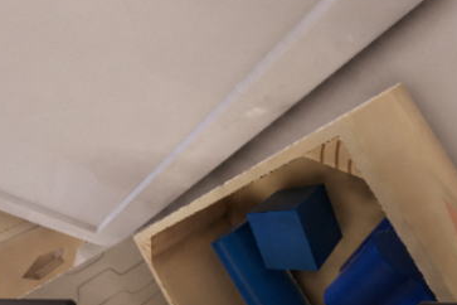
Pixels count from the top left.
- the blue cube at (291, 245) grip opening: 0.04 m
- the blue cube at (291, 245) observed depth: 0.14 m
